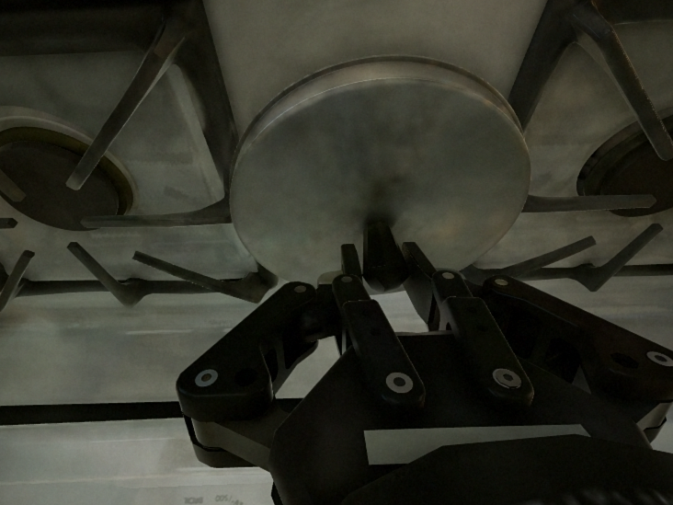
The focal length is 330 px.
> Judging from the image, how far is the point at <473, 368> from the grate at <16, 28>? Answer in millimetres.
The estimated distance from the grate at <16, 28> to the point at <473, 368> is 221mm.
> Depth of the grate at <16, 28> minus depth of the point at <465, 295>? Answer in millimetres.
The depth offset of the grate at <16, 28> relative to the point at <465, 295> is 25mm.
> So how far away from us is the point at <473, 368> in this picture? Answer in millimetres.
The depth of the point at <473, 368> is 82mm.
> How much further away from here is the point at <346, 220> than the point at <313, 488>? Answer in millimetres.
The depth of the point at <346, 220> minus the depth of the point at <313, 488> comes out to 110mm.
